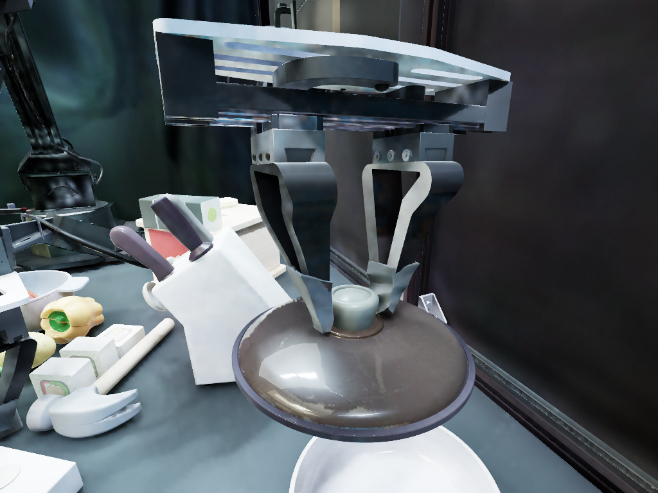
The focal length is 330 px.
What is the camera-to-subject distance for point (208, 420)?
0.889 ft

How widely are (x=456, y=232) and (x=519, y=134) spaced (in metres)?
0.11

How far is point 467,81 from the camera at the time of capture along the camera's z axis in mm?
154

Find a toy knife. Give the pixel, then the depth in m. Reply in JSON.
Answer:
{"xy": [123, 241], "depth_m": 0.256}

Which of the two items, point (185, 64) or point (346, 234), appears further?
point (346, 234)

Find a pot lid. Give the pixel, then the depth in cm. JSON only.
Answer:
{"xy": [421, 374], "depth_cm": 13.3}

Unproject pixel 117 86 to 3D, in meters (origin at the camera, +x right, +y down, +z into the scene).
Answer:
(-0.482, -0.366, 0.755)

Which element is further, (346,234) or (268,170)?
(346,234)

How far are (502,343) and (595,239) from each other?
0.12 meters

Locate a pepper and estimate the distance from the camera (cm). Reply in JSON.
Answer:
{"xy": [81, 313], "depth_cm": 36.4}

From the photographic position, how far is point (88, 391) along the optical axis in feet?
0.87

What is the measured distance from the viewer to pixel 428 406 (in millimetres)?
122

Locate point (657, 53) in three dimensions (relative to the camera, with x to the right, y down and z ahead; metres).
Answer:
(0.178, -0.105, 0.179)

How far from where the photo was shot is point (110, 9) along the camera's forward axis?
67.5 cm

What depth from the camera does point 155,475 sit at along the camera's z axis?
22.8 centimetres

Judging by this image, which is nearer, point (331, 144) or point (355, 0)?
point (355, 0)

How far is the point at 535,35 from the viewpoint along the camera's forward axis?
23.5cm

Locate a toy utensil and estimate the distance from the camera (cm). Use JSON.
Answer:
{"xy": [162, 207], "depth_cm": 24.9}

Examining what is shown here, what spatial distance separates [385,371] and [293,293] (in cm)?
35.8

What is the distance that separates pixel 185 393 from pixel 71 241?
161 millimetres

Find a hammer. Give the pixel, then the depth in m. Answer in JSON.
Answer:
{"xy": [96, 412], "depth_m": 0.250}

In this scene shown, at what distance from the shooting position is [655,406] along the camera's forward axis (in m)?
0.20
